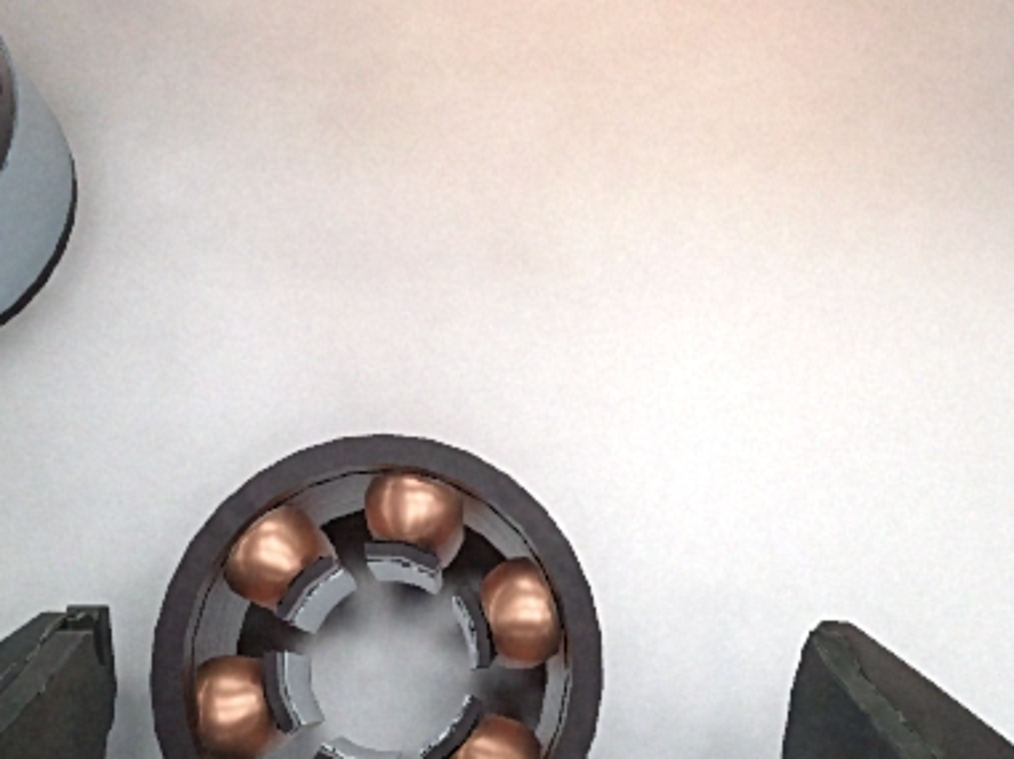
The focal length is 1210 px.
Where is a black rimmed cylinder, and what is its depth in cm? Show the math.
Position in the image: (272, 509)
Edges: (152, 656), (600, 656)
Size in pixels = 600 − 152 = 448 px
True size ≈ 3.5 cm
Distance = focal length × true size / size in pixels = 1210 × 3.5 / 448 = 9.5 cm
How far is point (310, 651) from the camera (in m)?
0.116
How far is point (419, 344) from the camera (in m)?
0.126
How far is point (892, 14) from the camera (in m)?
0.141
